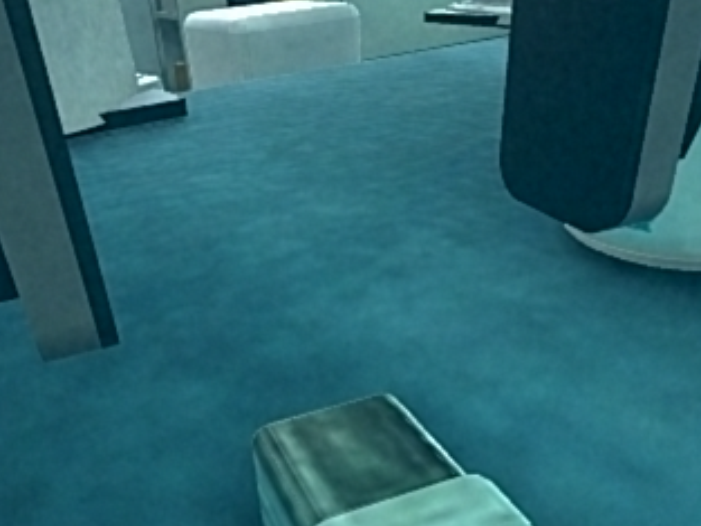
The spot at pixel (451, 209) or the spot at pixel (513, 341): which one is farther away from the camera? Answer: spot at pixel (451, 209)
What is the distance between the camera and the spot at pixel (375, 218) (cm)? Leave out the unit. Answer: 23.9
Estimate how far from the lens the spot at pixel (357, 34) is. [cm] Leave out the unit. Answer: 63.7
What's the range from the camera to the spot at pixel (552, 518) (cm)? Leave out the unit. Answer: 10.8
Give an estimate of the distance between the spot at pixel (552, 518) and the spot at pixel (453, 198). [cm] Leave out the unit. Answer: 15.7
